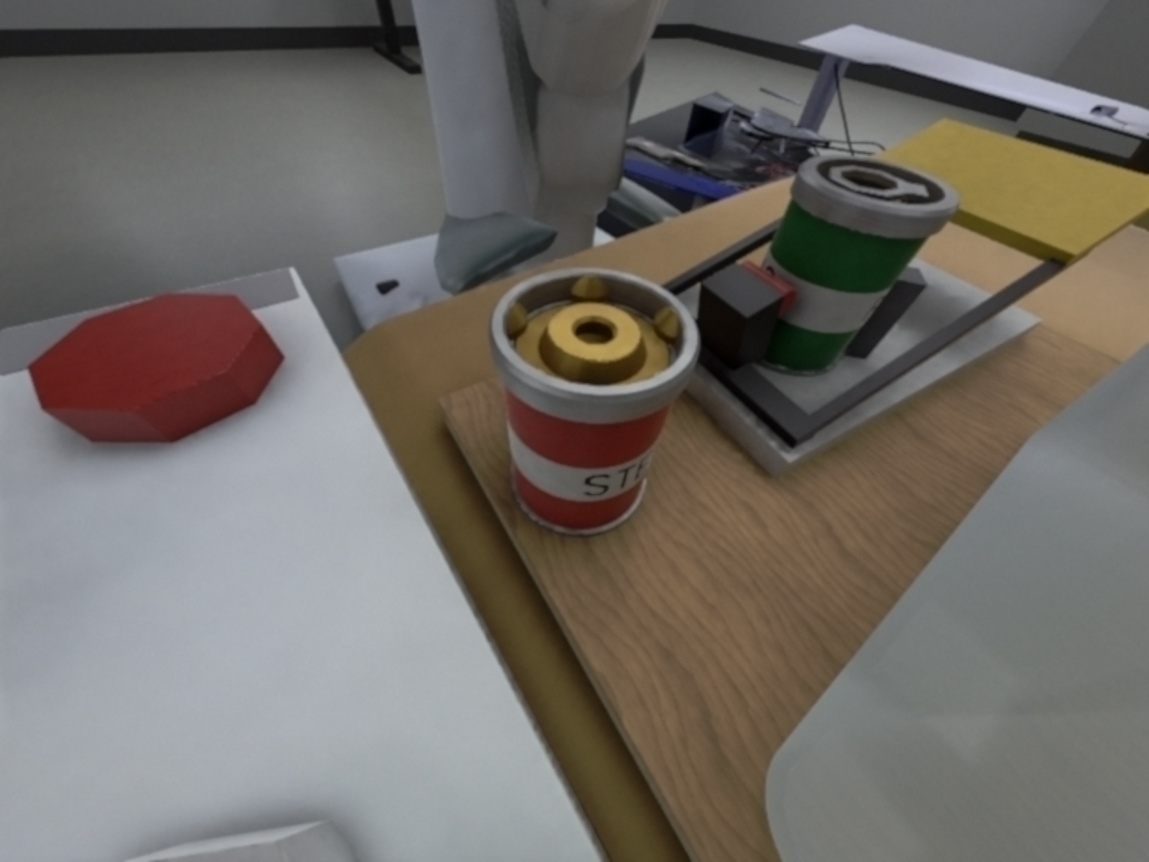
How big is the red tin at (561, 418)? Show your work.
True size: about 8.7 cm
Edge pixels: (525, 513), (619, 272)
Size in the image = sqrt((619 - 525)^2 + (513 - 272)^2) = 259 px
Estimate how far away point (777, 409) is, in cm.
15.4
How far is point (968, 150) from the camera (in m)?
0.203
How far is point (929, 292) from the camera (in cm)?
23.3
